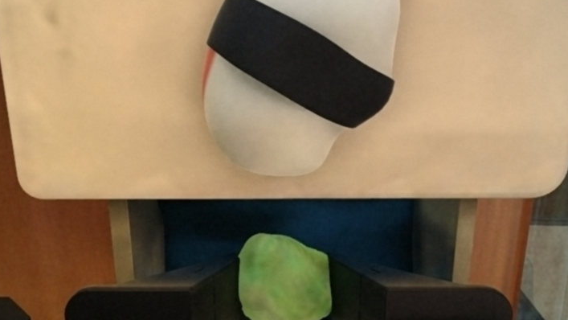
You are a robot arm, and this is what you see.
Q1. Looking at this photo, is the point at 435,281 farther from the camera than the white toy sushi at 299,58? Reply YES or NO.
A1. YES.

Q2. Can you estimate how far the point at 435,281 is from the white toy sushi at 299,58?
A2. 65 mm.

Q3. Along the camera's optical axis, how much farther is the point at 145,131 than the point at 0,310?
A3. 35 mm.

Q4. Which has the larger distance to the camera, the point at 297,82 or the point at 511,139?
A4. The point at 511,139.

